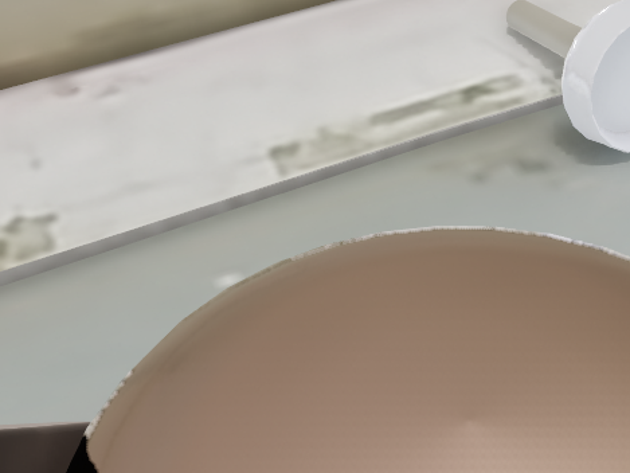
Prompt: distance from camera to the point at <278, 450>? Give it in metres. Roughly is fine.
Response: around 0.09 m

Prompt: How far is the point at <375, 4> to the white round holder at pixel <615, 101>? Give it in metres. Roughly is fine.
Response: around 0.12 m

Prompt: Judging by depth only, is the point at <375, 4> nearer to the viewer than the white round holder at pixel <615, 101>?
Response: no

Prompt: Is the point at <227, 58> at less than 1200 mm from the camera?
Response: yes

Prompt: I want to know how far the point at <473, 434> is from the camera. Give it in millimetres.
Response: around 90 mm

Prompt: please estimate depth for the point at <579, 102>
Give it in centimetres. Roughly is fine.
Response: around 53 cm

